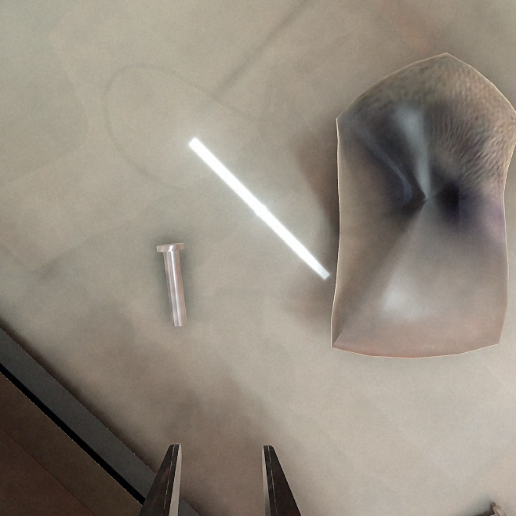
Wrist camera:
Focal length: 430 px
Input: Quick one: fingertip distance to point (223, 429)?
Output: 2.3 inches
